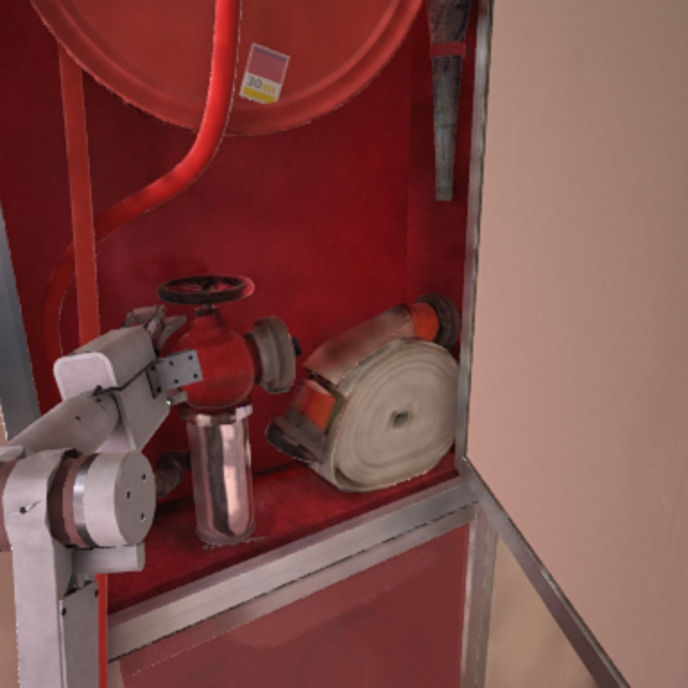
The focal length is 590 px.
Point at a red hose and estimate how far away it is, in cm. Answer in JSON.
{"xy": [68, 70], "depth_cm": 59.2}
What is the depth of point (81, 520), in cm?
27.7
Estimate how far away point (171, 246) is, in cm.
82.8
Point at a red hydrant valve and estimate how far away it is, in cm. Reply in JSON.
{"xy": [257, 362], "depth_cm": 77.5}
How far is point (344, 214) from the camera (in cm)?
96.3
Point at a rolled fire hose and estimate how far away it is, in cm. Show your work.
Position in the image: (398, 384)
Opposite edges: (341, 333), (413, 477)
Apparent size = √((413 - 341)² + (477 - 333)²) = 161 px
Physical size ≈ 26.6 cm
Distance from the camera = focal length · physical size / apparent size = 590 · 26.6 / 161 = 97.5 cm
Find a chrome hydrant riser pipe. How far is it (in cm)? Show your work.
Position in the image: (232, 486)
Opposite edges: (193, 487), (250, 479)
Apparent size = √((250 - 193)² + (487 - 479)²) = 58 px
Physical size ≈ 7.7 cm
Distance from the camera = focal length · physical size / apparent size = 590 · 7.7 / 58 = 78.3 cm
